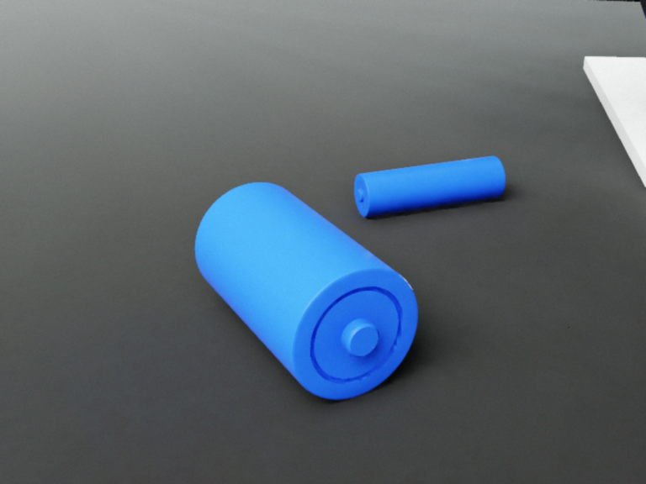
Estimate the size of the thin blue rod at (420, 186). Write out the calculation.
Real size ≈ 5.2 cm
Endpoints: (355, 196), (504, 174)
Size in the image = √((504 − 355)² + (196 − 174)²) = 151 px
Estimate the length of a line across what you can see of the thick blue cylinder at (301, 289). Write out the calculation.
Real size ≈ 3.2 cm
Endpoints: (256, 335), (352, 239)
Size in the image = √((352 − 256)² + (335 − 239)²) = 136 px
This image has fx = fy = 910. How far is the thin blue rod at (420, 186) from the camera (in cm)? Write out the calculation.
Distance = focal length × real size ÷ size in the image = 910 × 5.2 ÷ 151 = 31.3 cm
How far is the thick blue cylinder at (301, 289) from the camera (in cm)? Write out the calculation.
Distance = focal length × real size ÷ size in the image = 910 × 3.2 ÷ 136 = 21.4 cm
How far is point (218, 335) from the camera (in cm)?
23.6
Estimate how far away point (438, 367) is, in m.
0.222
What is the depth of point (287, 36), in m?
0.534
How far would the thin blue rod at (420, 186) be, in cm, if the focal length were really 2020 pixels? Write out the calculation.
Distance = focal length × real size ÷ size in the image = 2020 × 5.2 ÷ 151 = 69.6 cm
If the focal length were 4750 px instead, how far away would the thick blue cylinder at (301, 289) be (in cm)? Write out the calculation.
Distance = focal length × real size ÷ size in the image = 4750 × 3.2 ÷ 136 = 111.8 cm
